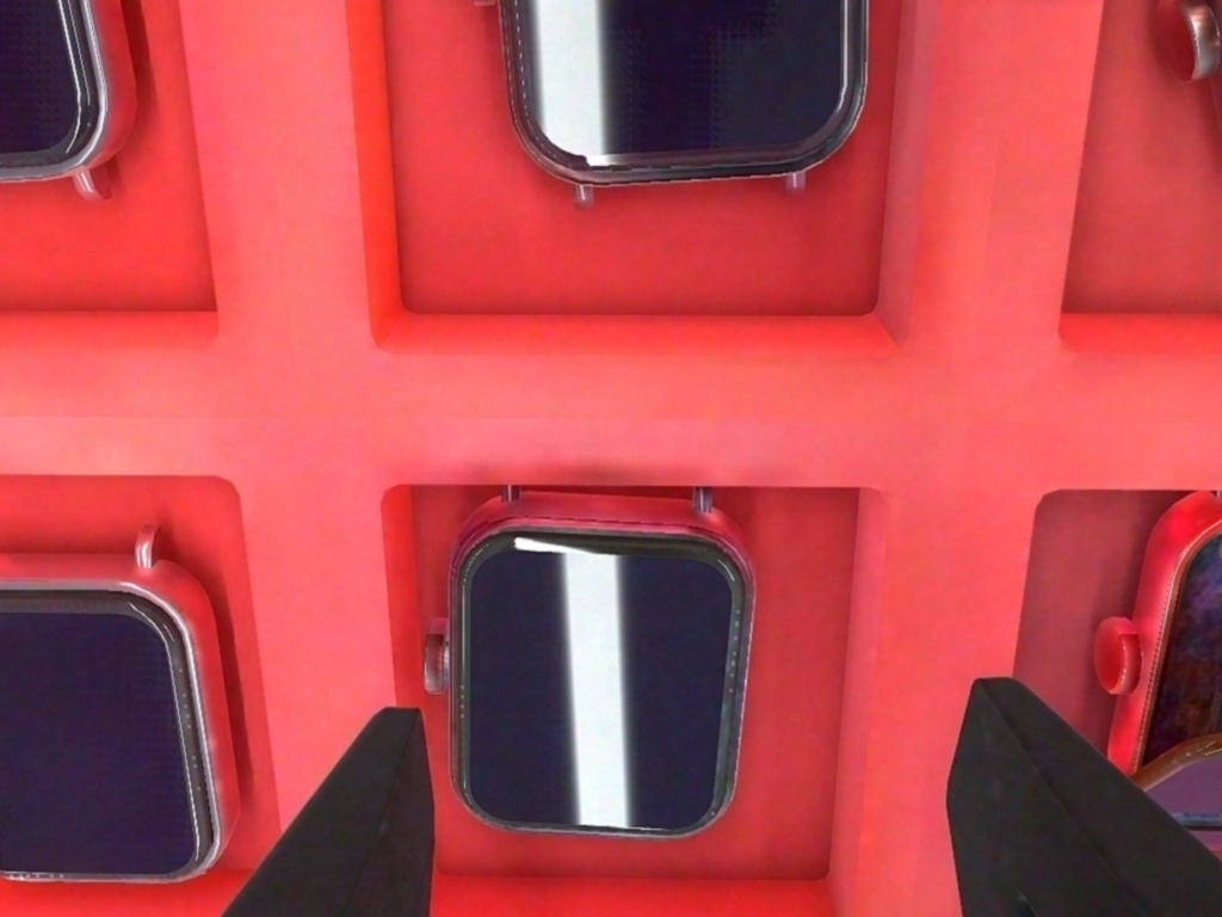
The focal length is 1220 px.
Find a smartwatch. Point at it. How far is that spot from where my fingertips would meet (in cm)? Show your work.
Where the fingertips would meet: at (691, 745), depth ≈ 9.3 cm
Smartwatch: at (642, 717), depth ≈ 14.4 cm
Ahead = object depth - fingertip depth = 14.4 - 9.3 = 5.1 cm
Right of the fingertips ≈ -0.2 cm
Down from the fingertips ≈ 0.8 cm
Total distance = sqrt(ahead^2 + right^2 + down^2) = sqrt(5.1^2 + (-0.2)^2 + 0.8^2) = 5.2 cm
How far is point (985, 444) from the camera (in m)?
0.129
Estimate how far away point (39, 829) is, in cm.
15.2
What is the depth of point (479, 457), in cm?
13.1
